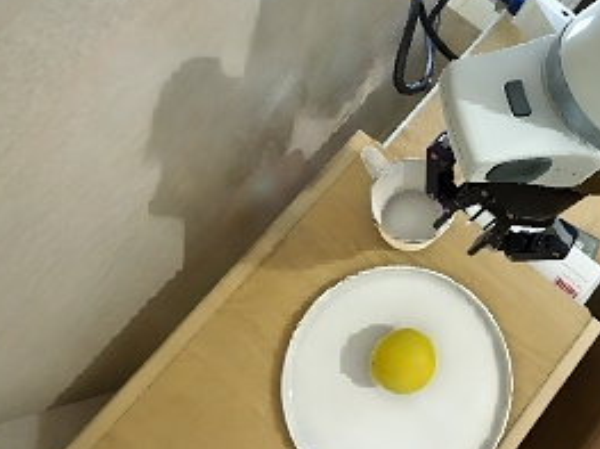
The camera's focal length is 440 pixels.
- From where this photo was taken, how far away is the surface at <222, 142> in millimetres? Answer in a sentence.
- Looking through the camera, the surface at <222, 142> is about 567 mm away.
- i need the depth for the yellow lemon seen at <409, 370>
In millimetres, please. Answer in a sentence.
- The yellow lemon seen at <409, 370> lies at roughly 440 mm from the camera.
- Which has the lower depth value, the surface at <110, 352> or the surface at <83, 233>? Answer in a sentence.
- Looking at the surface at <110, 352> and the surface at <83, 233>, the camera sits closer to the surface at <83, 233>.
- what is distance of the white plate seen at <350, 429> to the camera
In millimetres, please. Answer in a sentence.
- The white plate seen at <350, 429> lies at roughly 499 mm from the camera.
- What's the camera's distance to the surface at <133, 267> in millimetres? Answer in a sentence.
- Along the camera's viewing axis, the surface at <133, 267> is 620 mm out.
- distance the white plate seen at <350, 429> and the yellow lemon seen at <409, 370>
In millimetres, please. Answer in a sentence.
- A string stretched from the white plate seen at <350, 429> to the yellow lemon seen at <409, 370> would measure 117 mm.
